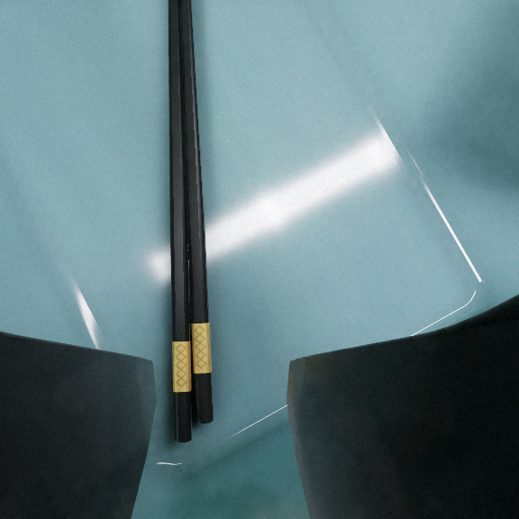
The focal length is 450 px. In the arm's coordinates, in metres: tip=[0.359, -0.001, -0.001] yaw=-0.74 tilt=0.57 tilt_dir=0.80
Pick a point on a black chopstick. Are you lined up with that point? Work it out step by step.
Black chopstick: at (192, 207)
Spot straight below the gripper: (218, 339)
Gap right in the picture ≈ -0.012 m
Gap up in the picture ≈ 0.054 m
Picture right, in the arm's axes = (cos(yaw), sin(yaw)) = (cos(-0.74), sin(-0.74)) = (0.738, -0.674)
Picture up, in the arm's axes = (-sin(yaw), cos(yaw)) = (0.674, 0.738)
Move = gap right · picture right + gap up · picture up = -0.012 · (0.738, -0.674) + 0.054 · (0.674, 0.738) = (0.028, 0.048) m
Target = tip + move = (0.359, -0.001) + (0.028, 0.048) = (0.387, 0.047) m
Distance to move = √(0.028² + 0.048²) = 0.056 m
Lined up (within 0.02 m)? 0.056 ≥ 0.02, so no
